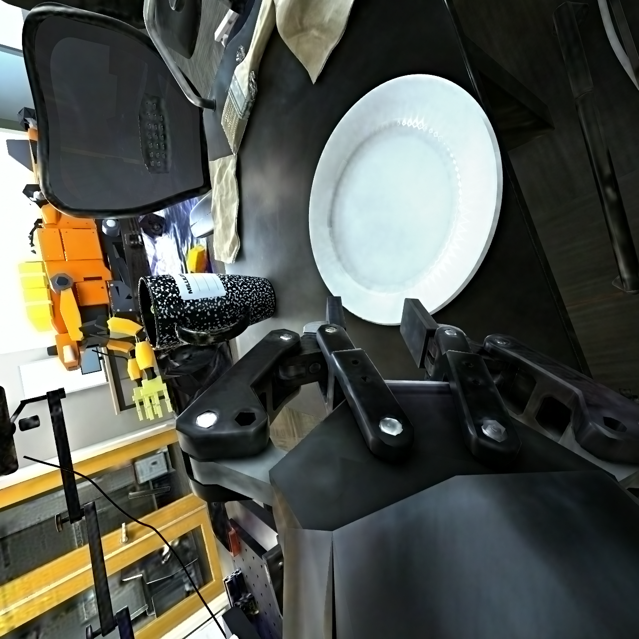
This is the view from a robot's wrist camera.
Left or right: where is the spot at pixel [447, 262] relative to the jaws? right
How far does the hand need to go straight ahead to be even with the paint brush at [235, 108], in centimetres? 33.3 cm
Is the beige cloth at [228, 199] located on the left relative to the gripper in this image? yes
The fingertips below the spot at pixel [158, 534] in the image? no
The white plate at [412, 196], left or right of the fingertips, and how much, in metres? right by 0.045 m
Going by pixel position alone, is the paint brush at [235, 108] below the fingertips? no
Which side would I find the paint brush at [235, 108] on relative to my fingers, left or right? left
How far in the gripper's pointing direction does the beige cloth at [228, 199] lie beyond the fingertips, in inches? 14.5 in
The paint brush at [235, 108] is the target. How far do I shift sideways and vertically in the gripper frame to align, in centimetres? left by 13.6 cm, up by 14.0 cm
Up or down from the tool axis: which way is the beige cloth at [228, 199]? up
